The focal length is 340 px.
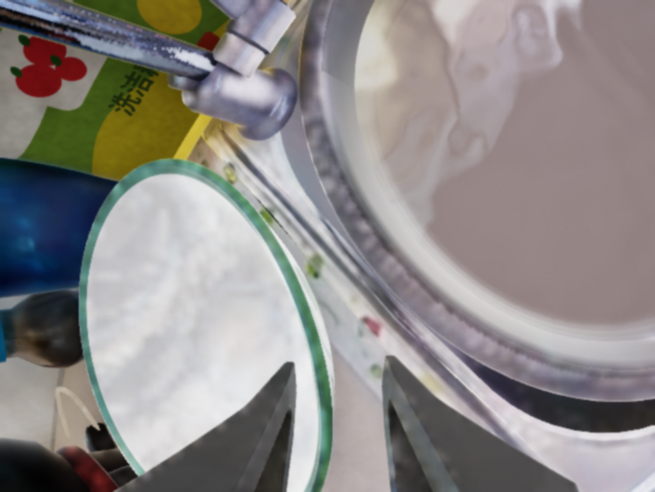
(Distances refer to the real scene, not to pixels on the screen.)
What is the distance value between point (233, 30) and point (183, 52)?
27mm

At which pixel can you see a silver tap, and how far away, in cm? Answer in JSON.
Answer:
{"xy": [254, 103], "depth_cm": 17.1}

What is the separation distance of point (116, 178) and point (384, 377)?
0.655ft

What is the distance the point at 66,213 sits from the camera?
17.3 cm

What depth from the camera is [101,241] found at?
0.560 feet

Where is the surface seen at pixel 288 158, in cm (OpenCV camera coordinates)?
(-2.4, -5.3, 20.0)

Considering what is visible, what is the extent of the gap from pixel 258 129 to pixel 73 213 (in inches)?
5.28

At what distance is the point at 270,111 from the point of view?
183 mm

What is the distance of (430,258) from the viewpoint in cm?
18.1

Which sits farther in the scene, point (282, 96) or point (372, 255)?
point (282, 96)

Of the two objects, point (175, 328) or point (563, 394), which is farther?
point (175, 328)

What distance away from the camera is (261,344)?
0.19m

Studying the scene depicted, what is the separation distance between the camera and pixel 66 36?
3.34 inches

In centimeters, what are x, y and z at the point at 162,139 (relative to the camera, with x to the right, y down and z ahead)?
(-10.5, -6.8, 19.2)

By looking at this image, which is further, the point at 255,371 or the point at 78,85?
the point at 255,371

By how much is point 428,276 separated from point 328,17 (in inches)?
6.56

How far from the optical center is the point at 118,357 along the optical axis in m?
0.19

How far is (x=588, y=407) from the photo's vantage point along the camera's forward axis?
0.454ft
